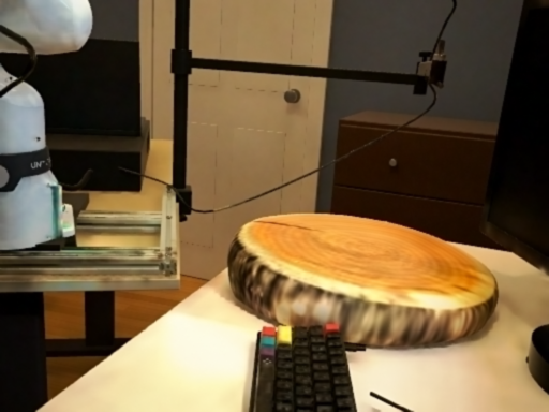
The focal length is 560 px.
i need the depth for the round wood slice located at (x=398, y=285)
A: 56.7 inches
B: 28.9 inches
B
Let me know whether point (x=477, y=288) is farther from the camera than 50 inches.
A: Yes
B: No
B
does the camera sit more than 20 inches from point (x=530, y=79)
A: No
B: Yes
B
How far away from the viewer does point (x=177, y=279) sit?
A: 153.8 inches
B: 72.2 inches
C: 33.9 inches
C
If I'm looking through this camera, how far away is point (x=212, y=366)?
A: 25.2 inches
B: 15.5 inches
A
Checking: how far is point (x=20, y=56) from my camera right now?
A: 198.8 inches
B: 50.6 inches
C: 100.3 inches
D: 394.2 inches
B
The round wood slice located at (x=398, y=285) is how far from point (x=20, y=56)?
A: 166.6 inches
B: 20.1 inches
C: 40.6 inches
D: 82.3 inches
C
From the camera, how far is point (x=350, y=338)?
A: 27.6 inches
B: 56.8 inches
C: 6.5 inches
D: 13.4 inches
A
